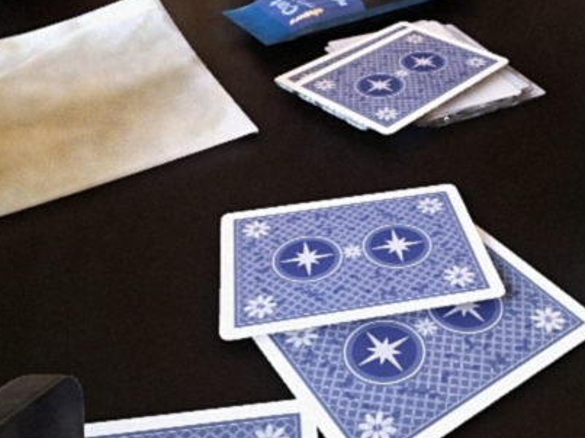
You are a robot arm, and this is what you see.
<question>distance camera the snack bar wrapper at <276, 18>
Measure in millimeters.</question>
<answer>356 mm from the camera.</answer>
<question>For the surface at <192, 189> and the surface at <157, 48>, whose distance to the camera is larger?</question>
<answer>Probably the surface at <157, 48>.</answer>
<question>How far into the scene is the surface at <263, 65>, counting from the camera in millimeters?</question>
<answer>It's roughly 344 mm from the lens.</answer>
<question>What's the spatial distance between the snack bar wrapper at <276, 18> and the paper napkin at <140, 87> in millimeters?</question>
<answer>Looks like 83 mm.</answer>
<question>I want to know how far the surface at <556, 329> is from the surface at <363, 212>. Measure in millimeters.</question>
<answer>About 82 mm apart.</answer>
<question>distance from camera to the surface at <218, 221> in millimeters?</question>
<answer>Roughly 251 mm from the viewpoint.</answer>
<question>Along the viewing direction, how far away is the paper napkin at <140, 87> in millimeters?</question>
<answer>It's 326 mm away.</answer>
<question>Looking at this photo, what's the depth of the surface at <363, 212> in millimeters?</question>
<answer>Maybe 243 mm.</answer>
